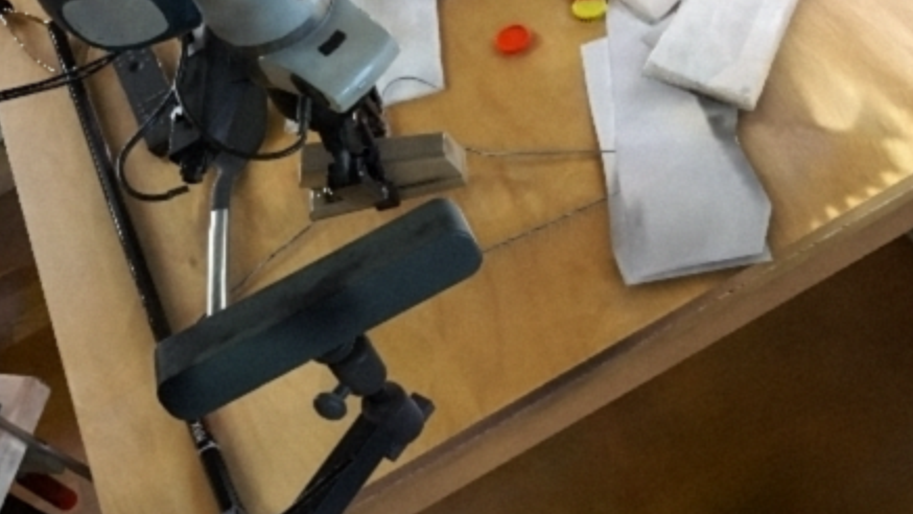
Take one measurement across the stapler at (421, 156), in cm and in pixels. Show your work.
Physical size ~ 5.1 cm
Endpoints: (417, 134), (429, 194)
Apparent size = sqrt((429 - 417)**2 + (194 - 134)**2) = 61 px
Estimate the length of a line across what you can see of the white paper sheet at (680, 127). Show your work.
Physical size ~ 11.7 cm
Endpoints: (599, 141), (737, 119)
Apparent size = sqrt((737 - 599)**2 + (141 - 119)**2) = 140 px
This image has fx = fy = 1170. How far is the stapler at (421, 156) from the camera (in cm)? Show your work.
Distance = focal length * physical size / apparent size = 1170 * 5.1 / 61 = 97.8 cm
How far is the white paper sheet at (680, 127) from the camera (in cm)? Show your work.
Distance = focal length * physical size / apparent size = 1170 * 11.7 / 140 = 97.8 cm
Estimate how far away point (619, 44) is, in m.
1.059
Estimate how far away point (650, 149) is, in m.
0.983
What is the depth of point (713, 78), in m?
0.977
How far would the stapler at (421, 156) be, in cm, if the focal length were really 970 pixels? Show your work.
Distance = focal length * physical size / apparent size = 970 * 5.1 / 61 = 81.1 cm
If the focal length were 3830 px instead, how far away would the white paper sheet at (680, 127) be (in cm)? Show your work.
Distance = focal length * physical size / apparent size = 3830 * 11.7 / 140 = 320.1 cm
